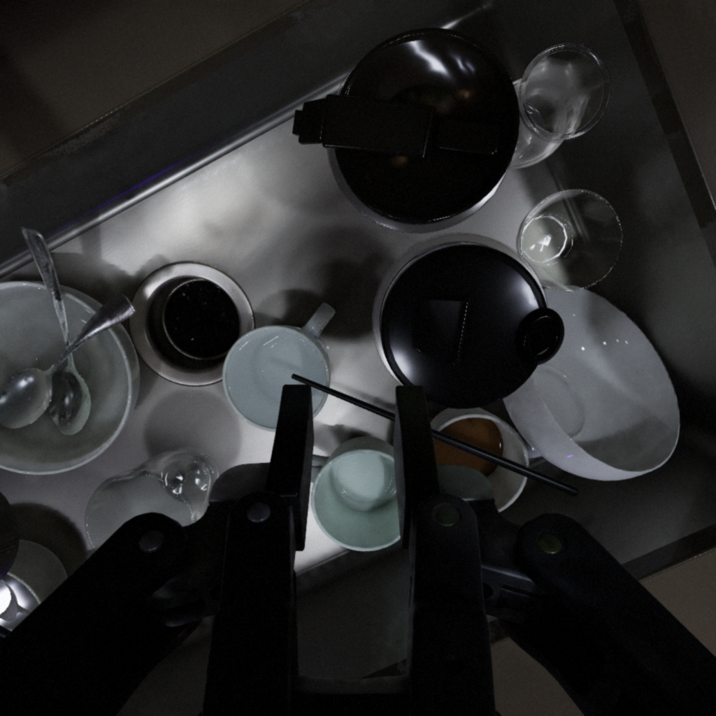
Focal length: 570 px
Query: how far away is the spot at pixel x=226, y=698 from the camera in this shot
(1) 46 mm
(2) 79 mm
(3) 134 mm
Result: 2
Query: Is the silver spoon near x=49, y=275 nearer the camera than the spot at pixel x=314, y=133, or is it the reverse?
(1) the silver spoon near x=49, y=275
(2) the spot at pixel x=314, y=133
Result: 2
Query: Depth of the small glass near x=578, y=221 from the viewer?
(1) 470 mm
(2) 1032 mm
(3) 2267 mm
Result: 1
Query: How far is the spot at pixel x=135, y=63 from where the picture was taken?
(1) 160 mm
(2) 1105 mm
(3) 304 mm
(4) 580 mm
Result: 3
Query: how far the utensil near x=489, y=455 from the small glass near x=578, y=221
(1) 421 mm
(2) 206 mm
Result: 2
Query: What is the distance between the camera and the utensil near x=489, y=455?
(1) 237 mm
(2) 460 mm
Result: 2
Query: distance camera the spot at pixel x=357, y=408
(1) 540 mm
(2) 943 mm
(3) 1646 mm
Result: 1
